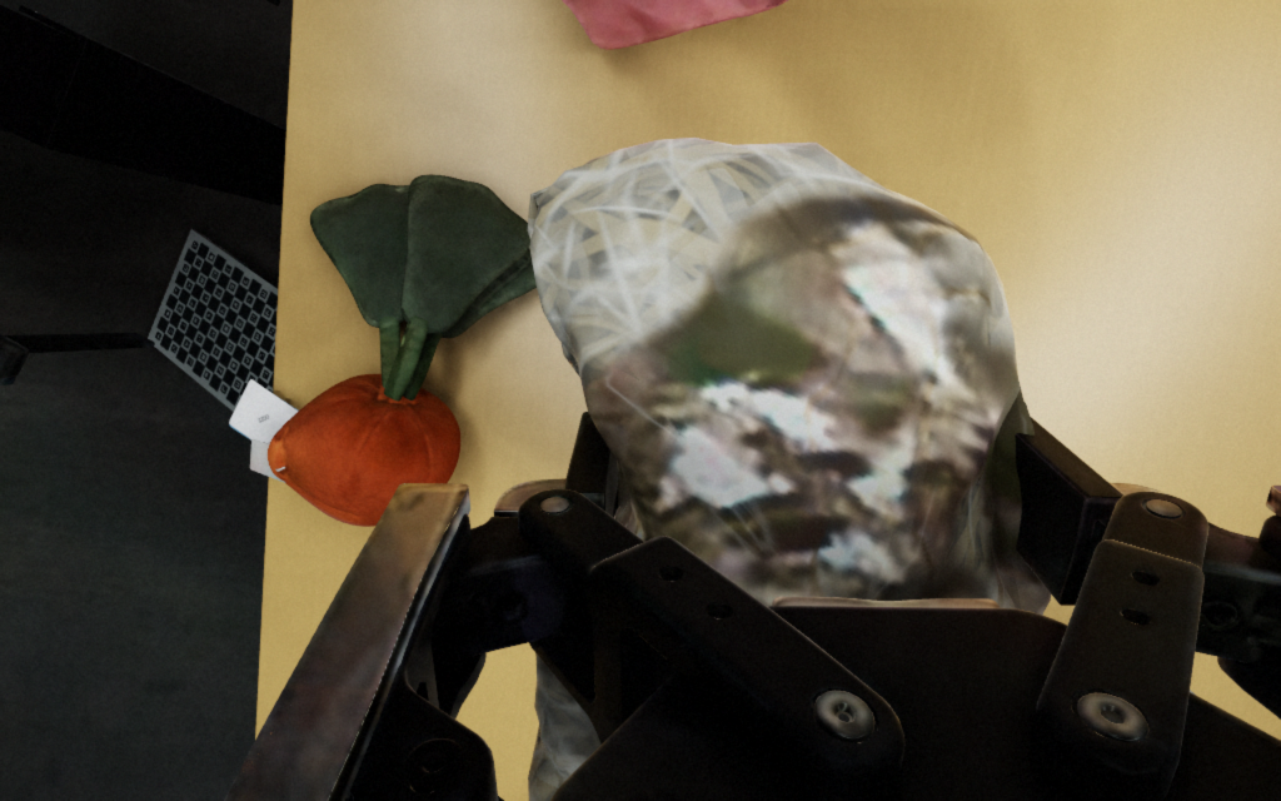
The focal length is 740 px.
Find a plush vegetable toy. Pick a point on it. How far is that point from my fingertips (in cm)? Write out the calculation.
Where the fingertips would meet: pixel (791, 432), depth ≈ 17.2 cm
Plush vegetable toy: pixel (378, 244), depth ≈ 38.6 cm
Forward = object depth − fingertip depth = 38.6 − 17.2 = 21.4 cm
Right of the fingertips ≈ -17.2 cm
Down from the fingertips ≈ -8.9 cm
Total distance = √(forward² + right² + down²) = √(21.4² + (-17.2)² + (-8.9)²) = 28.9 cm
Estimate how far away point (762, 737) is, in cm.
7.5
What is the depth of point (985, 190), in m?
0.403
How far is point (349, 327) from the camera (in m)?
0.410
